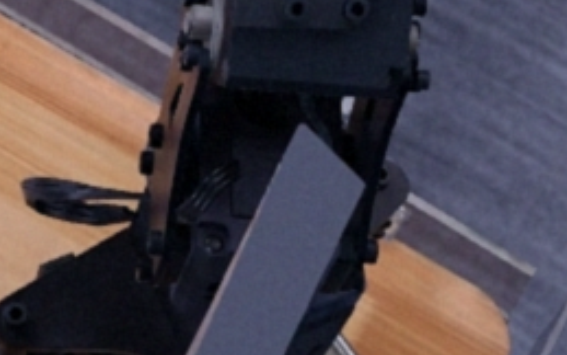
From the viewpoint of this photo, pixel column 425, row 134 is 58.2 inches away.
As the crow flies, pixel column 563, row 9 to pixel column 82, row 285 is 37.2 inches.
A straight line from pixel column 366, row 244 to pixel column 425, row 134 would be 36.6 inches long.
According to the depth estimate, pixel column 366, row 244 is 21.7 inches from the camera.
